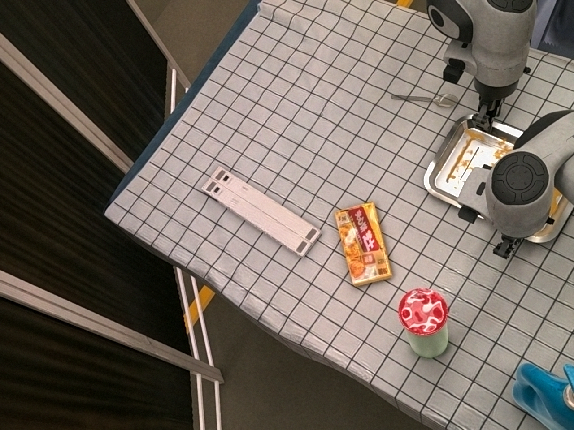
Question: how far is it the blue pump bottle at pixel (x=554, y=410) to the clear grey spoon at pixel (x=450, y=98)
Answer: 0.65 metres

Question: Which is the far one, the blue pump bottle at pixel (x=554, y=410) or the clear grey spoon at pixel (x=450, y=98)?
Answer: The clear grey spoon

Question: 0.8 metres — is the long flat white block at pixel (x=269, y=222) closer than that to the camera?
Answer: No

